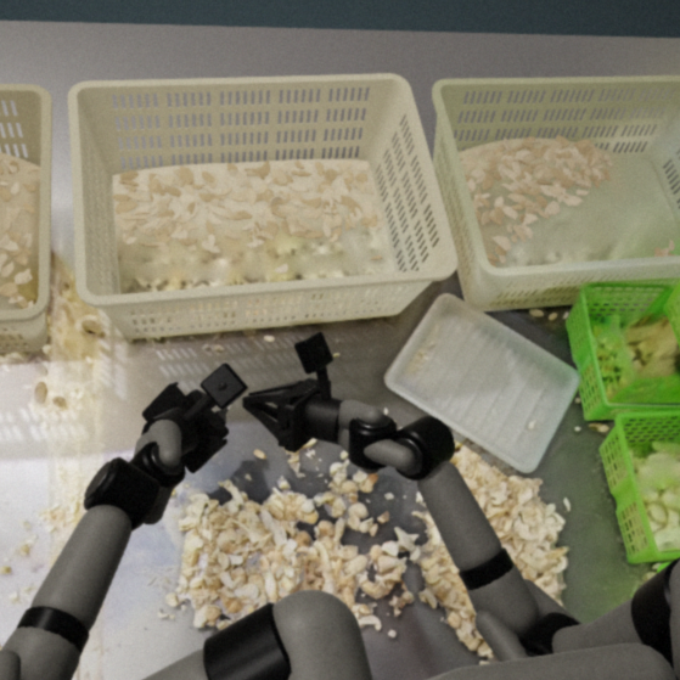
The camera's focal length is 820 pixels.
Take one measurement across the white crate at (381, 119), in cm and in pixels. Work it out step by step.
Actual span ≈ 52.4 cm
Edges: (73, 211), (441, 195)
Span in the image = √((441 − 73)² + (211 − 195)²) = 368 px
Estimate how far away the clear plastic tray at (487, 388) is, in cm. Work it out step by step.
Actual span ≈ 26.7 cm
Edges: (412, 334), (558, 426)
Span in the image = √((558 − 412)² + (426 − 334)²) = 173 px
Depth = focal length × actual span ÷ span in the image = 820 × 26.7 ÷ 173 = 126.6 cm
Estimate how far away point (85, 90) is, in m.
1.208
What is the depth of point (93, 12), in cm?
246.3
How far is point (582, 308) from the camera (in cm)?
128.9
